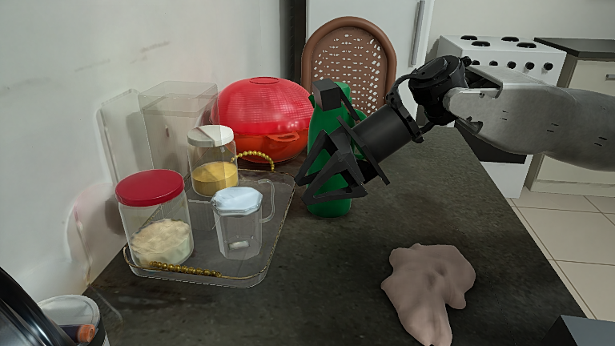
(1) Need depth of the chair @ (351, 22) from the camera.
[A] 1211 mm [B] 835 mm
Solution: A
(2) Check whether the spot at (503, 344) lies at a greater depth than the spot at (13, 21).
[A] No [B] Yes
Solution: B
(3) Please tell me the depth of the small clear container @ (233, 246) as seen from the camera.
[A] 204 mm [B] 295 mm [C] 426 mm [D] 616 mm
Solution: D
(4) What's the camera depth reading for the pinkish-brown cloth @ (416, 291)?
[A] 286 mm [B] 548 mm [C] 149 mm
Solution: B
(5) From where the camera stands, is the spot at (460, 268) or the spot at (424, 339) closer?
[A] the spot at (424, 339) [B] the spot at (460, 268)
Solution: A
